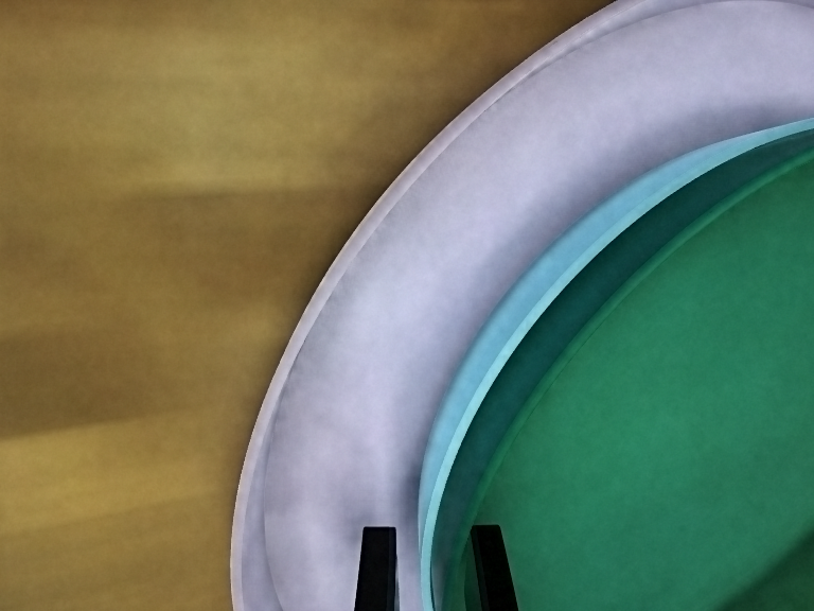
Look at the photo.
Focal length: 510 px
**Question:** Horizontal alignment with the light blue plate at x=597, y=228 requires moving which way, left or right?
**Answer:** That's right.

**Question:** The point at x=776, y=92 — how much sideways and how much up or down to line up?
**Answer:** Just 8.0 cm to the right and 9.8 cm up.

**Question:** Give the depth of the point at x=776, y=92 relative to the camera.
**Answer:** Its depth is about 11.9 cm.

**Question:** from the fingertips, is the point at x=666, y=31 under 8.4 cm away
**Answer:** no

